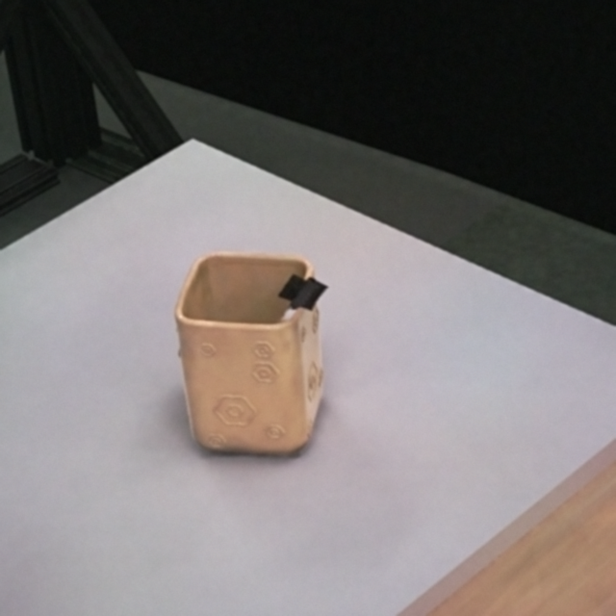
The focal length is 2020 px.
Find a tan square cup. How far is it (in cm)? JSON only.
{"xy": [254, 361], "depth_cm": 127.4}
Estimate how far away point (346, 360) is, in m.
1.41
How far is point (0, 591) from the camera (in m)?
1.24
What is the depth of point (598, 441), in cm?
131.3
